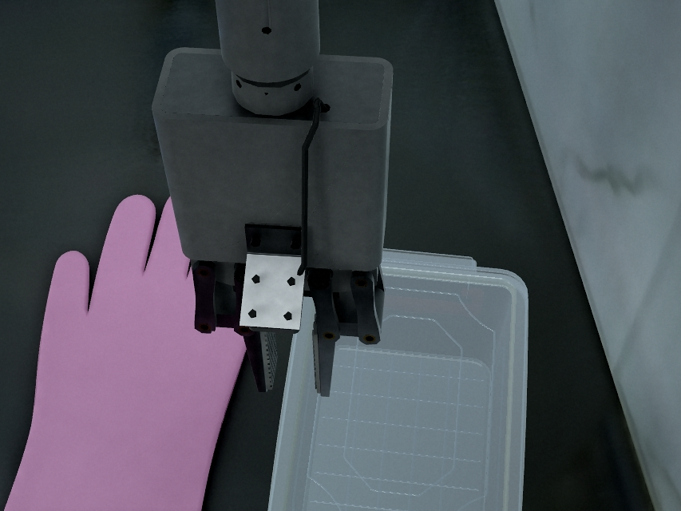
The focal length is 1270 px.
The surface at x=158, y=386 is at a depth of 83 cm.
The surface at x=576, y=299 is at a depth of 89 cm.
The surface at x=410, y=9 is at a depth of 104 cm.
The surface at x=441, y=40 is at a depth of 102 cm.
The surface at x=130, y=25 is at a depth of 103 cm.
The surface at x=511, y=45 is at a depth of 100 cm.
A straight line from the surface at x=667, y=419 to the surface at x=410, y=9 would be 44 cm long.
